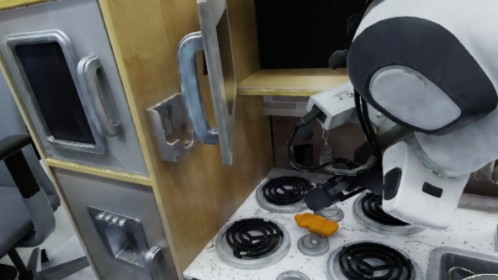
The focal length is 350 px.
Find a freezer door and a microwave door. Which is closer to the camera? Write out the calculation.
Freezer door: at (56, 46), depth ≈ 47.3 cm
Microwave door: at (209, 41), depth ≈ 31.0 cm
Compare the depths: 31.0 < 47.3
Closer: microwave door
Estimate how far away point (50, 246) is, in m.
1.705
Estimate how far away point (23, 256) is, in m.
1.673
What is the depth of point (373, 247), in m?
0.559
